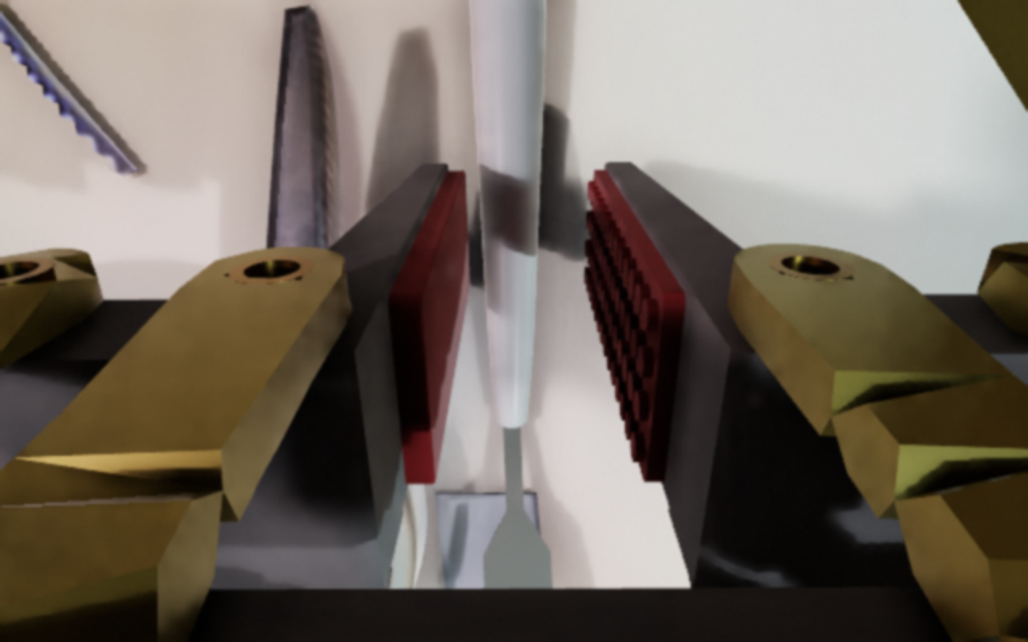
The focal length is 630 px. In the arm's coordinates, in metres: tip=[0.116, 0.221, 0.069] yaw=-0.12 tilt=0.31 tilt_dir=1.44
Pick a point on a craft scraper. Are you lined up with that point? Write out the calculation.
Craft scraper: at (508, 76)
Where the gripper would land: (526, 234)
Offset right in the image ≈ -0.002 m
Offset up in the image ≈ 0.027 m
Image right, in the arm's axes = (cos(yaw), sin(yaw)) = (cos(-0.12), sin(-0.12)) = (0.993, -0.120)
Image up, in the arm's axes = (-sin(yaw), cos(yaw)) = (0.120, 0.993)
Move = offset right * image right + offset up * image up = -0.002 * (0.993, -0.120) + 0.027 * (0.120, 0.993) = (0.001, 0.027) m
New position = tip + move = (0.116, 0.221) + (0.001, 0.027) = (0.117, 0.248) m
Length of the move = sqrt(0.001^2 + 0.027^2) = 0.027 m
Lined up (within 0.02 m)? 0.027 >= 0.02, so no
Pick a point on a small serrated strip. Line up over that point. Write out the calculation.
Small serrated strip: at (34, 69)
Where the gripper would land: (526, 234)
Offset right in the image ≈ -0.091 m
Offset up in the image ≈ 0.031 m
Image right, in the arm's axes = (cos(yaw), sin(yaw)) = (cos(-0.12), sin(-0.12)) = (0.993, -0.120)
Image up, in the arm's axes = (-sin(yaw), cos(yaw)) = (0.120, 0.993)
Move = offset right * image right + offset up * image up = -0.091 * (0.993, -0.120) + 0.031 * (0.120, 0.993) = (-0.087, 0.042) m
New position = tip + move = (0.116, 0.221) + (-0.087, 0.042) = (0.029, 0.263) m
Length of the move = sqrt((-0.087)^2 + 0.042^2) = 0.097 m
Already lined up (within 0.02 m)? 0.097 >= 0.02, so no
